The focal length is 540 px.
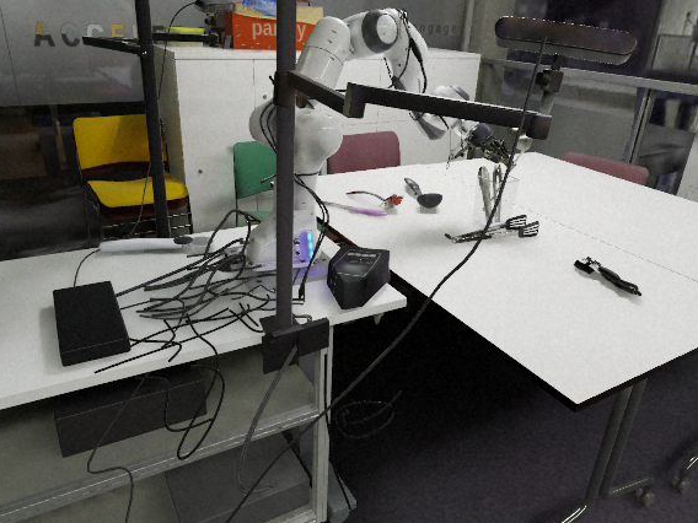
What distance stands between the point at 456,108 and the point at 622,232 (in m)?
1.351

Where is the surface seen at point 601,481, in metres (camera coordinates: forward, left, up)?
(1.482, -0.700, -0.611)

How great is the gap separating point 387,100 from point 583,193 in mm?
1726

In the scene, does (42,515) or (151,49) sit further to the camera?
(42,515)

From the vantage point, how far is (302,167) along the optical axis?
1.294 meters

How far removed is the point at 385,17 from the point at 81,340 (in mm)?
1002

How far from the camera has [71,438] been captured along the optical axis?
3.899 ft

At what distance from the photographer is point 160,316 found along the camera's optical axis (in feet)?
3.832

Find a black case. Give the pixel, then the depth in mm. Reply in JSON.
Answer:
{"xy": [365, 274], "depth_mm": 1244}

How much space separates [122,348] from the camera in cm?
104.4

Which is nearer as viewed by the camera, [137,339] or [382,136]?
[137,339]

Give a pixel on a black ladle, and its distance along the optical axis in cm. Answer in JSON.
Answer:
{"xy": [422, 198], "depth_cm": 190.7}

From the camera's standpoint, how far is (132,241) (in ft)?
4.813

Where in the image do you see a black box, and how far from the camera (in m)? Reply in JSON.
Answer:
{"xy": [96, 316], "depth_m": 1.106}

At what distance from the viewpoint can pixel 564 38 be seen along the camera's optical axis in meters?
0.670

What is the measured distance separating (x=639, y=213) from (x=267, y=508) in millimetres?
1676

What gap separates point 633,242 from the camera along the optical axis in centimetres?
174.7

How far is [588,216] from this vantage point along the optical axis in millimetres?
1956

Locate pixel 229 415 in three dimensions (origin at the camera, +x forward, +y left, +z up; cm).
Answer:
(134.4, 29.8, -38.4)

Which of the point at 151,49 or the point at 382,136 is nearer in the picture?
the point at 151,49
